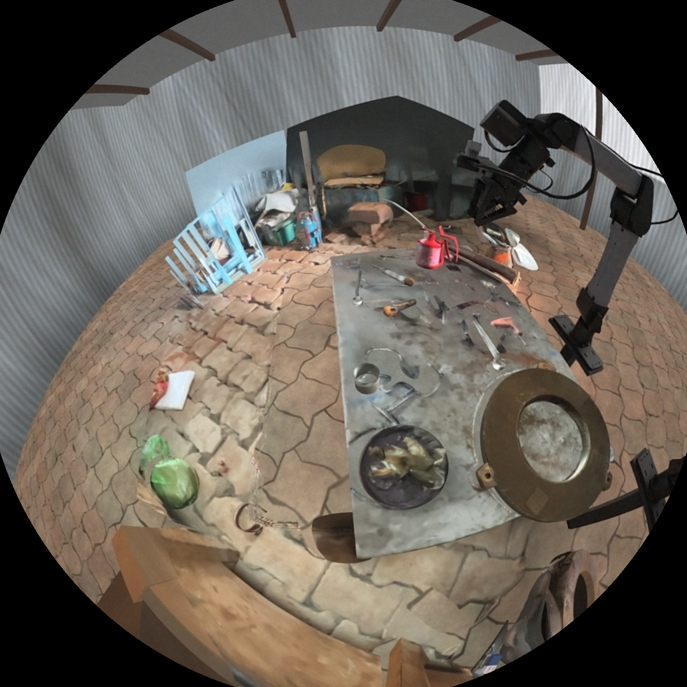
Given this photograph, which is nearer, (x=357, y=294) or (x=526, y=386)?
(x=526, y=386)

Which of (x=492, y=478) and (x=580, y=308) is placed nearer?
(x=492, y=478)

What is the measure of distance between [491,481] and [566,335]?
1.568 ft

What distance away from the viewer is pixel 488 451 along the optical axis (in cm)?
33.4

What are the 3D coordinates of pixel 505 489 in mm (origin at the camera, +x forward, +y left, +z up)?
(282, -254, -228)

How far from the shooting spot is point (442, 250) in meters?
0.75

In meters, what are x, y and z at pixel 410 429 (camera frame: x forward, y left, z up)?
(0.385, -0.111, -0.143)

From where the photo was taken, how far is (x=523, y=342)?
0.50 metres

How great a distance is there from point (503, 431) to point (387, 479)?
218mm

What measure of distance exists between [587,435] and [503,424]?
0.693ft

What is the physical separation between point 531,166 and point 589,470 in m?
0.54

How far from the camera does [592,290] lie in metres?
0.36

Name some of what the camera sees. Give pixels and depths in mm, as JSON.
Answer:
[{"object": "dark brown handle", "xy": [498, 268], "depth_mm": 681}, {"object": "brown round ring plate", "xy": [495, 440], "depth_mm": 344}, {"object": "small metal cup", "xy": [363, 384], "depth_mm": 448}, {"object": "red oil can", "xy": [432, 248], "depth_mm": 716}]

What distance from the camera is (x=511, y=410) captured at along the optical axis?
375 millimetres

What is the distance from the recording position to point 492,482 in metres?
0.30

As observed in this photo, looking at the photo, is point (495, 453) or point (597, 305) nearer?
point (495, 453)

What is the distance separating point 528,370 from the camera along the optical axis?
0.42 m

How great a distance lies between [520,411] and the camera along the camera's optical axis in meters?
0.37
